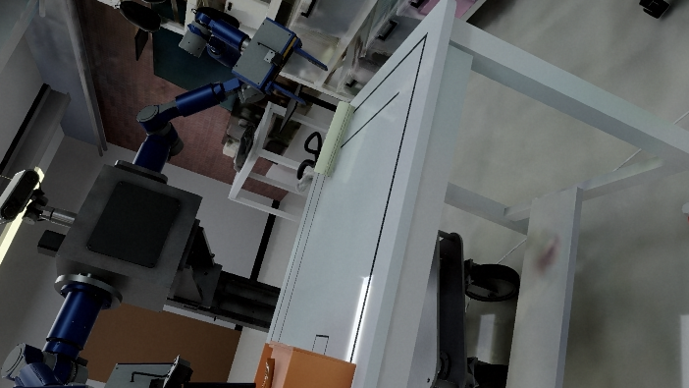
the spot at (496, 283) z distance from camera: 1544 millimetres
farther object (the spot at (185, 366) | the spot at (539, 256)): the spot at (539, 256)
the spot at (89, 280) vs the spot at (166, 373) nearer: the spot at (166, 373)
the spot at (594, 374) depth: 1229 millimetres
